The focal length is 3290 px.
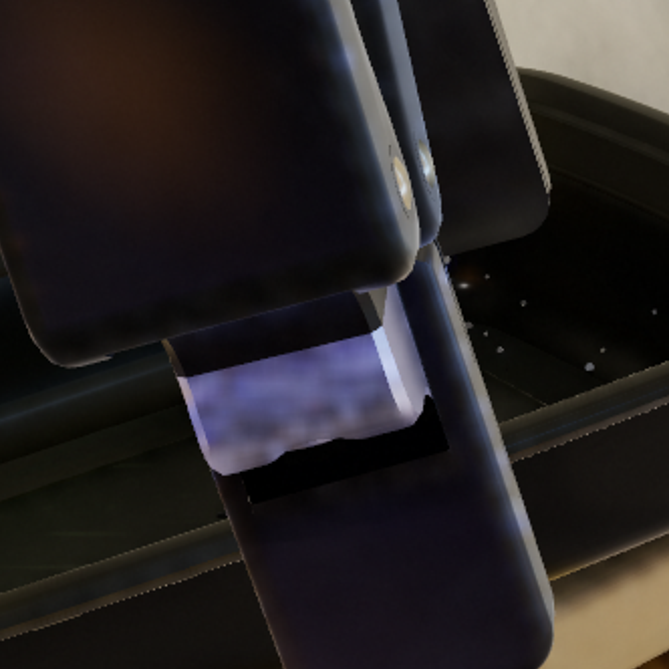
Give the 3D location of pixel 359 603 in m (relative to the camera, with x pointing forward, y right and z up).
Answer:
(0.263, 0.002, -0.021)

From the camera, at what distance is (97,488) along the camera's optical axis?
598 millimetres

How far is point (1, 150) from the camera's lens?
0.223 meters

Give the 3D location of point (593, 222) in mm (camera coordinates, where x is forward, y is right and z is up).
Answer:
(634, 50, 21)

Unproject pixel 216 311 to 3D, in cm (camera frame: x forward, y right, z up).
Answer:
(22.6, -0.8, 0.2)

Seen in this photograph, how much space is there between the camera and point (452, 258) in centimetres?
66.2

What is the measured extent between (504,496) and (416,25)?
0.306 feet

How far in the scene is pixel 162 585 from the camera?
503mm

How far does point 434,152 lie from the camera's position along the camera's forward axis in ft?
1.140

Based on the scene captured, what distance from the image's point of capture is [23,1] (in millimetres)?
219

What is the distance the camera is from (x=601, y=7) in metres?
0.805

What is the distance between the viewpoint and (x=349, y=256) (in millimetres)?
223

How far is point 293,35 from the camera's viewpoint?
8.59 inches
